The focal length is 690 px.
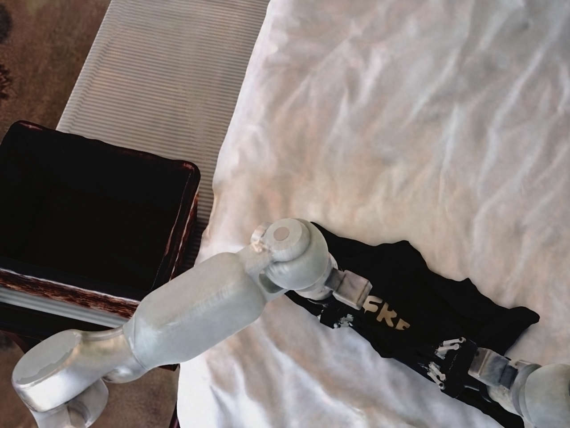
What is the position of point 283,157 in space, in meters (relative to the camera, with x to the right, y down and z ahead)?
(-0.003, -0.120, 1.468)

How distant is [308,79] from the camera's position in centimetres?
157.2

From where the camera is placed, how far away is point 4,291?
4.989 ft

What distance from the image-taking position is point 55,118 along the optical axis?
2255mm

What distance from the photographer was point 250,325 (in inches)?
51.44

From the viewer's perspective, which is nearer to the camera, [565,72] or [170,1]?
[565,72]

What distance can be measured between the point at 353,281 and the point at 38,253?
34.79 inches

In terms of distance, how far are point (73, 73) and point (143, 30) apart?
1.902 feet

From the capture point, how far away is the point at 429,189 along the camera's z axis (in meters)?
1.469

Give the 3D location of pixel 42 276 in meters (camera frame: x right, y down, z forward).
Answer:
(-0.468, 0.120, 1.322)

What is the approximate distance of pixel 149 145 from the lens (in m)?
1.702

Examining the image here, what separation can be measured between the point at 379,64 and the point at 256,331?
698mm

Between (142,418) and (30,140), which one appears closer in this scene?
(30,140)

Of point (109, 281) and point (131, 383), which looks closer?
point (109, 281)

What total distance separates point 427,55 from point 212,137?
0.555m

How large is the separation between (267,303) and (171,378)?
2.213 ft

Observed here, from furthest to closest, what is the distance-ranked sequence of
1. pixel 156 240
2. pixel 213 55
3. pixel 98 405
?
pixel 213 55
pixel 156 240
pixel 98 405

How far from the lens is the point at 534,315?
4.244 feet

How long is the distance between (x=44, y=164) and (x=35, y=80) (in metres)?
0.894

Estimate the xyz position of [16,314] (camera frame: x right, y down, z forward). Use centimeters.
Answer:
(-52.4, 19.5, 133.7)

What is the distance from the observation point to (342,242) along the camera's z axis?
137.3 cm

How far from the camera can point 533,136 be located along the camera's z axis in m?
1.524

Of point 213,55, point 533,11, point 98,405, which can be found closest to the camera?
point 98,405
